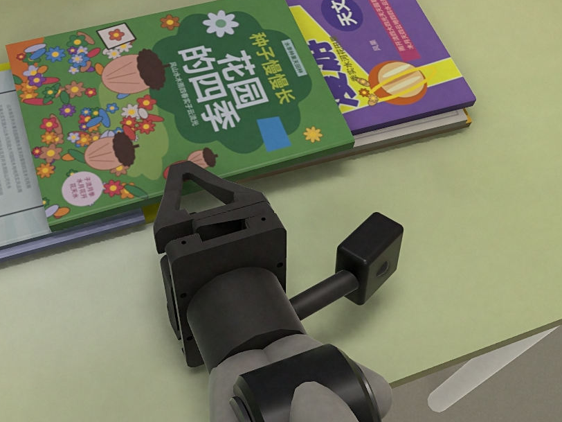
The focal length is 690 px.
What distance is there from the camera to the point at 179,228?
38.1 cm

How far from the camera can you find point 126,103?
1.597 ft

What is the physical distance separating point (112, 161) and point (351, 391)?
24.9 centimetres

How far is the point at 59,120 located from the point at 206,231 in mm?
164

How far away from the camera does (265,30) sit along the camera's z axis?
0.529 meters

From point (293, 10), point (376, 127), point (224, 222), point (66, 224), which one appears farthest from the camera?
point (293, 10)

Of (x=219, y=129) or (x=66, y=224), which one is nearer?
(x=66, y=224)

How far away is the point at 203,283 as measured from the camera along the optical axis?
375 mm

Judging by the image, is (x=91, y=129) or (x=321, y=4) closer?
(x=91, y=129)

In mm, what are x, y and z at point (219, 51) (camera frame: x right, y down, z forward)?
(-46, -120, 516)

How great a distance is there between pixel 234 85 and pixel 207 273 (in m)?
0.181

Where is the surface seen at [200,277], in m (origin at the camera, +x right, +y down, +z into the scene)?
(-0.043, 0.036, 0.370)

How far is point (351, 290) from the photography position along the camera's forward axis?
0.405m

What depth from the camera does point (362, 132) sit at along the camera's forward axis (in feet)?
1.699

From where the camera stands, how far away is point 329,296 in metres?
0.395

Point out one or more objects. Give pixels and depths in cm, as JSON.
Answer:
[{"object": "green picture book", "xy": [127, 134], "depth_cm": 47.5}, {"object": "yellow edged book", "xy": [290, 169], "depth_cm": 51.2}]

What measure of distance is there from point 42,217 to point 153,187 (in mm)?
75

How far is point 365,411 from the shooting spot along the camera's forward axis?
0.291m
